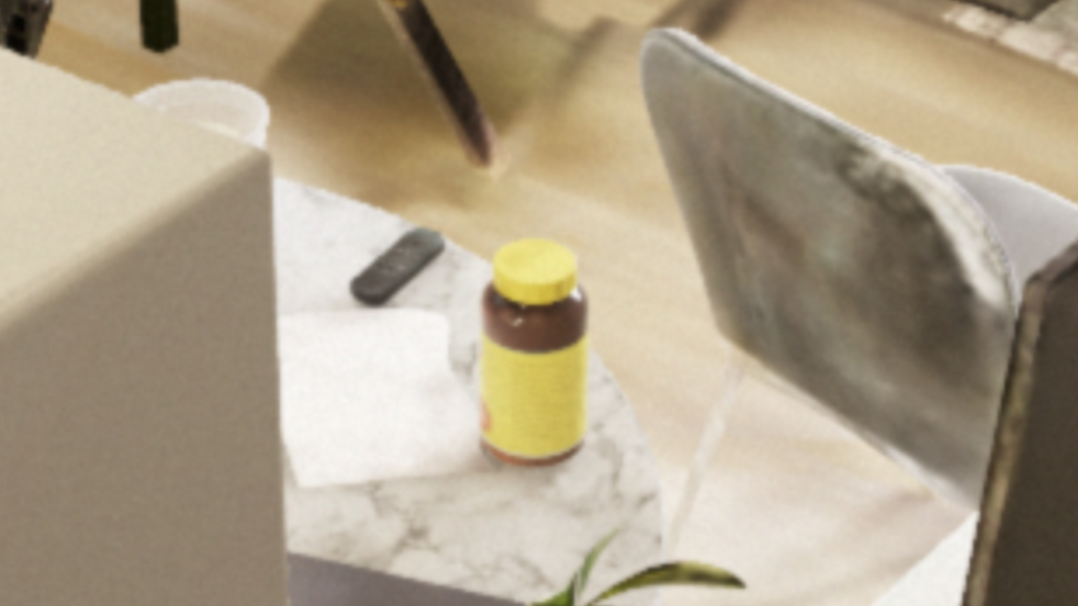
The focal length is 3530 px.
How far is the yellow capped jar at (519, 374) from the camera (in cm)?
257.3
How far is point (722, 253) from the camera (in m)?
3.179
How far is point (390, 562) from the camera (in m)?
2.511
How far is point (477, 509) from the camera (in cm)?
256.6
